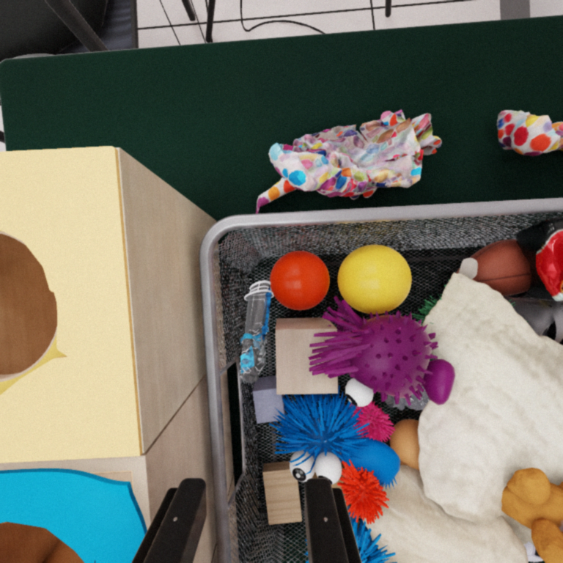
How much reach is still needed along the approach axis to get level with point (445,470)? I need it in cm. Number only.
Answer:
8.4
Required end-effector translation to the purple spiky toy at pixel (397,347)? I need it in cm.
Answer:
right: 9.0, up: 3.5 and forward: 7.5
Approach-axis distance from fingertips to the red spiky ball at pixel (362,491), please. I need it in cm. Number only.
Answer:
8.4
how far up or down should you move the gripper, in its own frame, to line up on the crushed clear plastic bottle at pixel (254,320)? I need it in cm.
Answer:
up: 4.6
please estimate depth for the mesh bin at pixel (207,315)
I need it in cm. Number only.
Answer:
17.6
